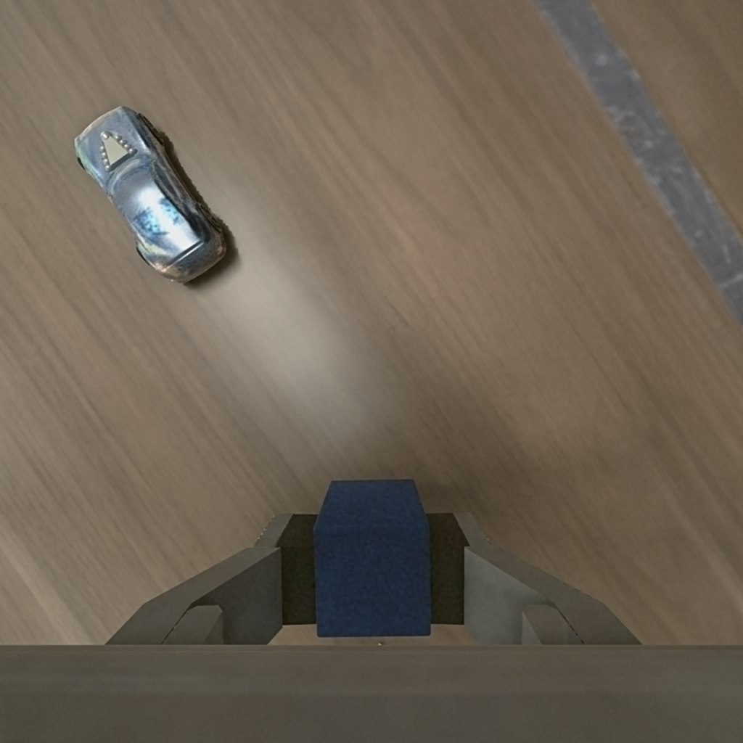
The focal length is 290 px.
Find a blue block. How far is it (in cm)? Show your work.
Location: (392, 590)
Endpoints: (315, 559), (429, 557)
Size in pixels = sqrt((429 - 315)^2 + (559 - 557)^2) = 114 px
Real size ≈ 2.5 cm
Depth = focal length * real size / size in pixels = 290 * 2.5 / 114 = 6.4 cm
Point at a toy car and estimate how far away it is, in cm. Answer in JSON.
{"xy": [159, 213], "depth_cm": 11.7}
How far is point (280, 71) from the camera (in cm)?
13.4
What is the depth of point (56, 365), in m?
0.140
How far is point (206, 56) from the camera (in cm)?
13.4
